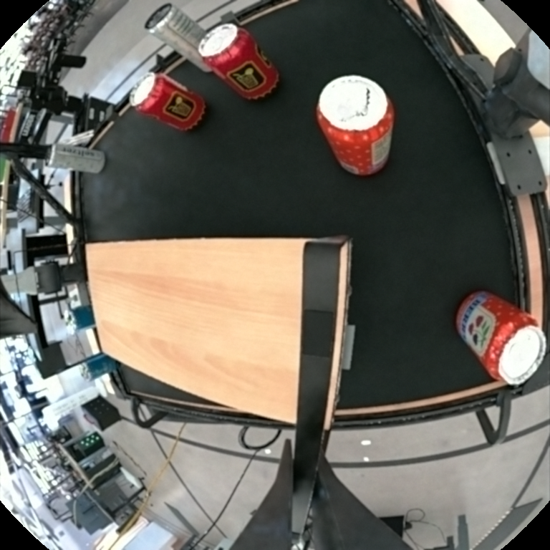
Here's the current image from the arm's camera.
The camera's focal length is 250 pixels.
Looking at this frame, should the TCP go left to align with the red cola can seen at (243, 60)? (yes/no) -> Yes.
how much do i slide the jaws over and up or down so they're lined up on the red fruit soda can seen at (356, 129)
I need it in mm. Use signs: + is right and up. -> (+49, +190)
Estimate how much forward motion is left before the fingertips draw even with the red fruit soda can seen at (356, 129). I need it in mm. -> 67
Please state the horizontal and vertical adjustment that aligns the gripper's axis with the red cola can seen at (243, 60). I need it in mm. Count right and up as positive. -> (-50, +327)
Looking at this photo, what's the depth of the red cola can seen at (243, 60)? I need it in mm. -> 207
